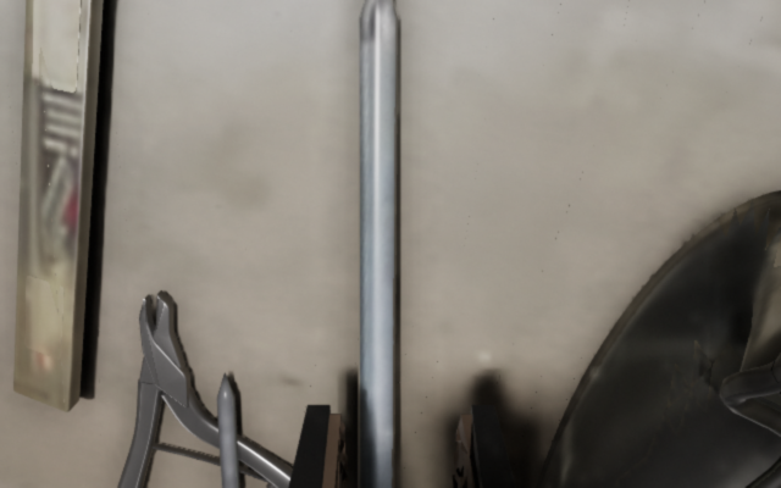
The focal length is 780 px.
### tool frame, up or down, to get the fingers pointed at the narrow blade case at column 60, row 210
up

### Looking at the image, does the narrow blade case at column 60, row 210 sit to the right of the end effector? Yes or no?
No.

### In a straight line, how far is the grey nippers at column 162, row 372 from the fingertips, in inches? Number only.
2.3

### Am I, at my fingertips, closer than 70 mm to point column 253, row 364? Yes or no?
Yes.

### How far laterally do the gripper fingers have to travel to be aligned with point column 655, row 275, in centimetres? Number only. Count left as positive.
-5.5

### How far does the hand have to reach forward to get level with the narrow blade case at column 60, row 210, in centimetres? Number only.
3.1

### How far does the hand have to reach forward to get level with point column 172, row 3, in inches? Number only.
2.1

